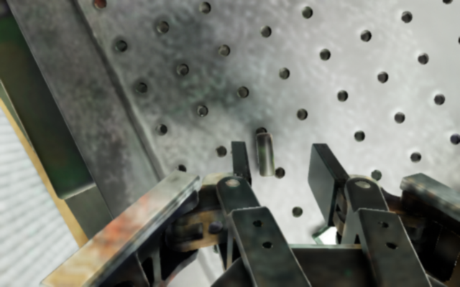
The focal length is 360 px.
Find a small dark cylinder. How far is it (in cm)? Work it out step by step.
Location: (264, 165)
Edge pixels: (263, 132), (267, 177)
Size in the image = √((267 − 263)² + (177 − 132)²) = 45 px
Real size ≈ 2.5 cm
Distance from the camera = focal length × real size / size in the image = 360 × 2.5 / 45 = 20.0 cm
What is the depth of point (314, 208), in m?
0.210
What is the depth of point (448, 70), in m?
0.206
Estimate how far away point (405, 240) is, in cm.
9.4
